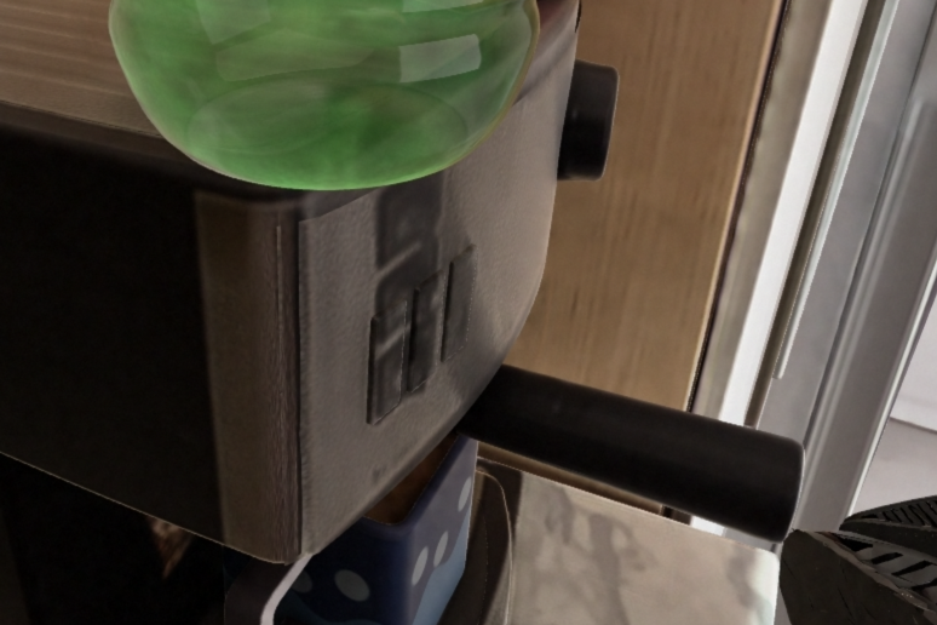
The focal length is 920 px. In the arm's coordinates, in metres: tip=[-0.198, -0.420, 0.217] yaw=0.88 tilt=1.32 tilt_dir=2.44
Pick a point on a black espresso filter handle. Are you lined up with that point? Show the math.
Black espresso filter handle: pixel (723, 475)
Spot straight below the gripper: below the picture
Offset right in the picture ≈ 0.101 m
Offset up in the picture ≈ 0.096 m
Picture right, in the arm's axes = (cos(yaw), sin(yaw)) = (cos(0.88), sin(0.88)) = (0.637, 0.771)
Picture up, in the arm's axes = (-sin(yaw), cos(yaw)) = (-0.771, 0.637)
Move = offset right × picture right + offset up × picture up = 0.101 × (0.637, 0.771) + 0.096 × (-0.771, 0.637) = (-0.010, 0.139) m
New position = tip + move = (-0.198, -0.420) + (-0.010, 0.139) = (-0.208, -0.281) m
Length of the move = √((-0.010)² + 0.139²) = 0.139 m
Lined up (within 0.02 m)? 0.139 ≥ 0.02, so no
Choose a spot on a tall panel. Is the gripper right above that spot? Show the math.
Tall panel: pixel (759, 311)
Spot straight below the gripper: below the picture
Offset right in the picture ≈ 0.212 m
Offset up in the picture ≈ 0.309 m
Picture right, in the arm's axes = (cos(yaw), sin(yaw)) = (cos(0.88), sin(0.88)) = (0.637, 0.771)
Picture up, in the arm's axes = (-sin(yaw), cos(yaw)) = (-0.771, 0.637)
Move = offset right × picture right + offset up × picture up = 0.212 × (0.637, 0.771) + 0.309 × (-0.771, 0.637) = (-0.103, 0.360) m
New position = tip + move = (-0.198, -0.420) + (-0.103, 0.360) = (-0.301, -0.060) m
Length of the move = √((-0.103)² + 0.360²) = 0.374 m
Lined up (within 0.02 m)? 0.374 ≥ 0.02, so no
